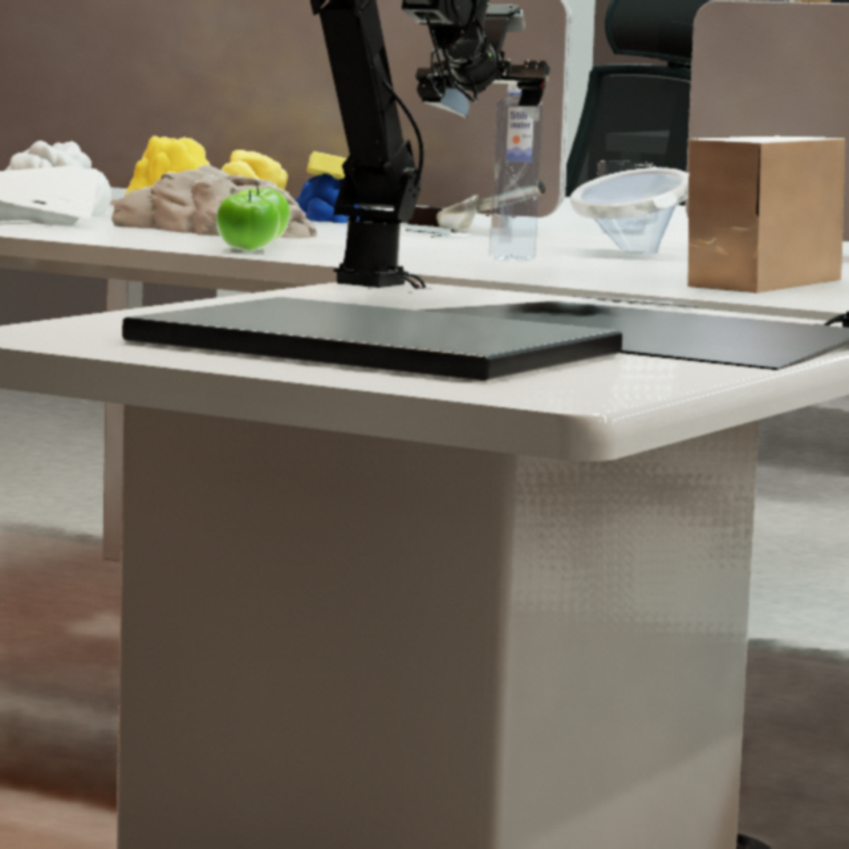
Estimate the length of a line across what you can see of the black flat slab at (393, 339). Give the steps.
Real size: about 41.1 cm
Edge pixels: (140, 314), (589, 359)
Apparent size = sqrt((589 - 140)^2 + (359 - 314)^2) = 451 px
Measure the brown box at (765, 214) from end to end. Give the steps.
Real size: about 18.0 cm
Edge pixels: (765, 291), (766, 136)
Apparent size = sqrt((766 - 765)^2 + (291 - 136)^2) = 155 px
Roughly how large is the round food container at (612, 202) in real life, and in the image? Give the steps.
Real size: about 13.2 cm
Edge pixels: (573, 210), (673, 210)
Apparent size = 673 - 573 = 100 px
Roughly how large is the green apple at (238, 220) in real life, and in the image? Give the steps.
Real size: about 8.0 cm
Edge pixels: (216, 220), (279, 220)
Apparent size = 279 - 216 = 63 px
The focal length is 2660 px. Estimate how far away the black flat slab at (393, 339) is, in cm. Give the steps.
Depth = focal length * real size / apparent size = 2660 * 41.1 / 451 = 242.4 cm
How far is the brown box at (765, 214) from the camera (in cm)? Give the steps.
Depth = focal length * real size / apparent size = 2660 * 18.0 / 155 = 308.9 cm
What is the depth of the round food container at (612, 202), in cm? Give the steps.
Depth = focal length * real size / apparent size = 2660 * 13.2 / 100 = 351.1 cm
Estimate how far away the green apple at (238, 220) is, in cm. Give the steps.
Depth = focal length * real size / apparent size = 2660 * 8.0 / 63 = 337.8 cm
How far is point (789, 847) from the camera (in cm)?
348.4
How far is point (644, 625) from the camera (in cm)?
251.2
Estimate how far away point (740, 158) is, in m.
3.059
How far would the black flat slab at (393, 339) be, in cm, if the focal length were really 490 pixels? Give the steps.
Depth = focal length * real size / apparent size = 490 * 41.1 / 451 = 44.7 cm
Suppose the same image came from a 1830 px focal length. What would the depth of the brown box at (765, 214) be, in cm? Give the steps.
Depth = focal length * real size / apparent size = 1830 * 18.0 / 155 = 212.5 cm
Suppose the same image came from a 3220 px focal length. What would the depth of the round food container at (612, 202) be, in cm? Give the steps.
Depth = focal length * real size / apparent size = 3220 * 13.2 / 100 = 425.0 cm
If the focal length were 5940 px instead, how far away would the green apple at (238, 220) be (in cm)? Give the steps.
Depth = focal length * real size / apparent size = 5940 * 8.0 / 63 = 754.3 cm
